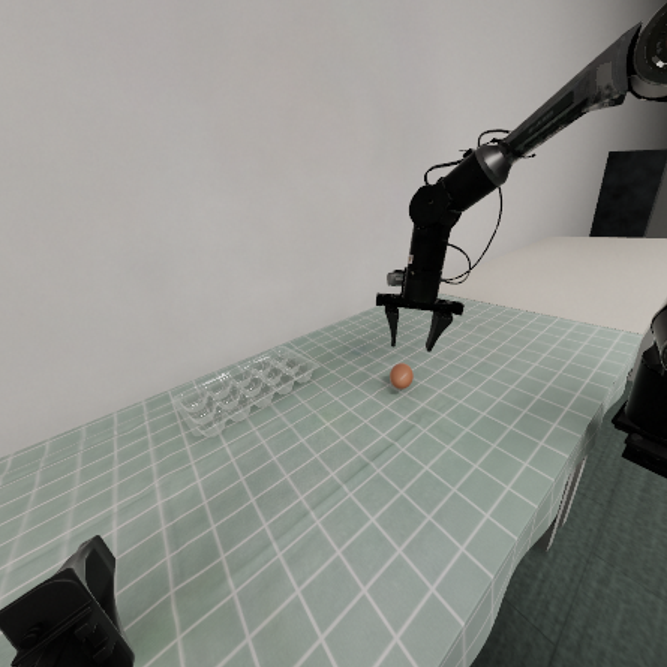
- the clear egg tray at x=252, y=384 distance from lens (inches): 22.6
- straight-line distance pixel x=324, y=417 to pixel x=522, y=402 (inches): 12.6
- camera range to pixel x=84, y=420 (inches): 21.5
